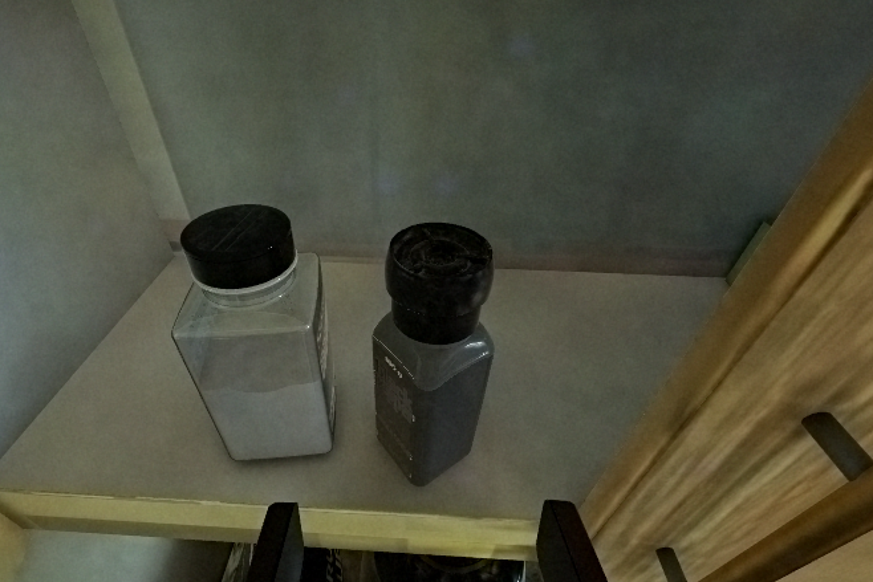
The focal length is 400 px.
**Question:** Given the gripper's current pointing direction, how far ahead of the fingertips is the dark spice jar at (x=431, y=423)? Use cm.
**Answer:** Roughly 9.6 centimeters ahead of the tips.

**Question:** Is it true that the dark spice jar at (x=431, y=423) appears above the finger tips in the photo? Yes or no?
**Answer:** Yes.

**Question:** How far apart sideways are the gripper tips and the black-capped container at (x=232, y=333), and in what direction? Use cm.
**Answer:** My estimate is 8.9 centimeters to the left.

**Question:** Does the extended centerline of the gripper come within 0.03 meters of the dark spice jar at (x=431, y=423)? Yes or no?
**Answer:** No

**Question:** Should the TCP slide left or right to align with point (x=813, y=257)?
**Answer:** For point (x=813, y=257), it's right.

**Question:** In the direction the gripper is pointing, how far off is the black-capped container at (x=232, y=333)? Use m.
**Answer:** Around 0.102 meters to go.

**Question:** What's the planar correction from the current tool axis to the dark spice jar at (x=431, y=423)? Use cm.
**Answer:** It's 1.4 centimeters to the right and 5.9 centimeters down in the gripper's frame.

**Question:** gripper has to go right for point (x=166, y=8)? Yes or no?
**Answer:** No

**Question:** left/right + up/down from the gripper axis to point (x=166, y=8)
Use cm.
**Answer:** In the end effector's frame, pointing the fingers straight at point (x=166, y=8) calls for a shift of 19.2 centimeters to the left and 17.3 centimeters up.

